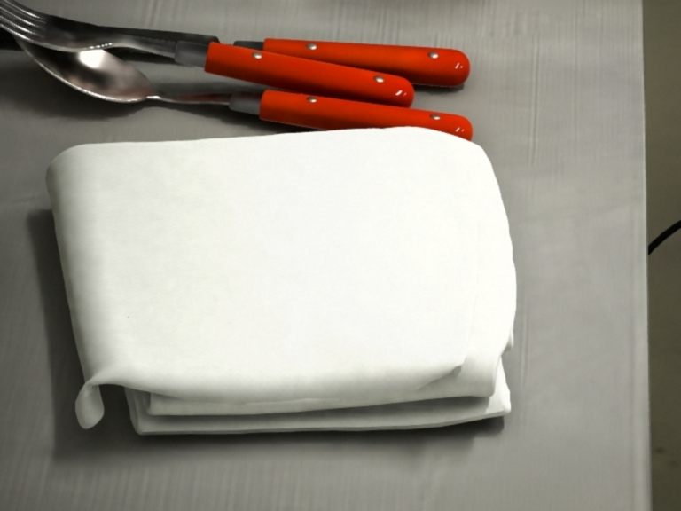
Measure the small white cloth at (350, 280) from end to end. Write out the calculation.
True size ≈ 16.4 cm
Edge pixels: (66, 296), (515, 271)
Size in the image = √((515 - 66)² + (296 - 271)²) = 450 px
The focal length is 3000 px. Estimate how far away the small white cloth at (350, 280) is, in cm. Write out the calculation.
Distance = focal length × true size / size in the image = 3000 × 16.4 / 450 = 109.3 cm
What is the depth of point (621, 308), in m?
1.142
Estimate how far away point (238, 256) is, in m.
1.101
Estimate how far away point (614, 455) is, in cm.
107.3
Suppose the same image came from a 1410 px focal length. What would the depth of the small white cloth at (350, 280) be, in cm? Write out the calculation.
Distance = focal length × true size / size in the image = 1410 × 16.4 / 450 = 51.4 cm
